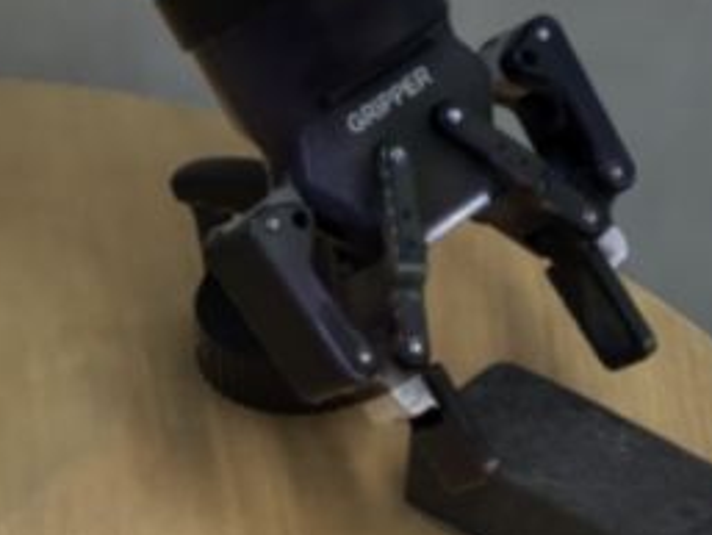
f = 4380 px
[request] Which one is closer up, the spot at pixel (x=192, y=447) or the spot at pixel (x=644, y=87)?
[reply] That's the spot at pixel (x=192, y=447).
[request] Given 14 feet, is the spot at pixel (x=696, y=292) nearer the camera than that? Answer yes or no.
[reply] Yes.
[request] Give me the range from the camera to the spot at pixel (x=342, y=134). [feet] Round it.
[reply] It's about 4 feet away.
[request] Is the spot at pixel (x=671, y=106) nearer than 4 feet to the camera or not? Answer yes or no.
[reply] No.
